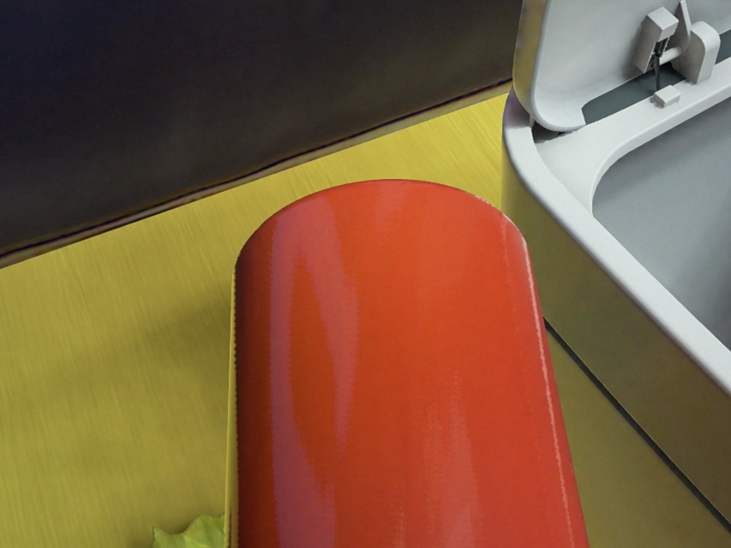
For the surface at (371, 467) and the surface at (139, 183), whose distance to the camera is larger?
the surface at (139, 183)

Looking at this photo, what's the depth of the surface at (440, 246)?
17.6 centimetres

Quick check: how far is the surface at (440, 246) from the surface at (168, 477)?
39.2 centimetres

Find which of the surface at (711, 210) and the surface at (602, 304) lies farther from the camera.
the surface at (711, 210)

Going by depth from the camera, is the surface at (579, 388) the nearer one relative to the surface at (168, 477)? Write 1 for yes and 0 for no.
1

